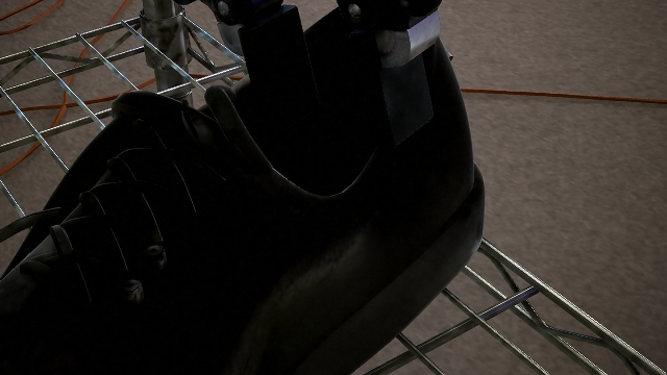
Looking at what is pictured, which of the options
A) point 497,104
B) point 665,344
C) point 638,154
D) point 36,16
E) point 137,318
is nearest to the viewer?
point 137,318

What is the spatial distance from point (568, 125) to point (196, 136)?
4.510 ft

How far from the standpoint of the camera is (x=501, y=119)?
1628 millimetres

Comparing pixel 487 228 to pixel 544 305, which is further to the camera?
pixel 487 228

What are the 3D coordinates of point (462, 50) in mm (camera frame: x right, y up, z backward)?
(240, 256, -1840)

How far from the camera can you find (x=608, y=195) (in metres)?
1.44

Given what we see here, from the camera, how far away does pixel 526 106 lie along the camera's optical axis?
1658 mm

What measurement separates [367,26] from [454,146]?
0.363 feet

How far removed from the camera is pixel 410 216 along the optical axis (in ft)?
1.15

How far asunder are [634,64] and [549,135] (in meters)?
0.30

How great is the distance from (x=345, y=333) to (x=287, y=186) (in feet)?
0.20

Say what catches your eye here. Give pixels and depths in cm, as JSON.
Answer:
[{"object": "wire rack", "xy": [169, 45], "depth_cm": 62.0}]

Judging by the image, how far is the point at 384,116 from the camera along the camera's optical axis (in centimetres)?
28.4

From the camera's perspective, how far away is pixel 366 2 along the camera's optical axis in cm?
26.4

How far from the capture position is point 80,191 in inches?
12.26

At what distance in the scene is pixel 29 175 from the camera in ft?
5.11

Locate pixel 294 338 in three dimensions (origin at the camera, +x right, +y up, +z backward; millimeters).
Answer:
(-13, -49, -319)

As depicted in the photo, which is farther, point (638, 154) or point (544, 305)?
point (638, 154)
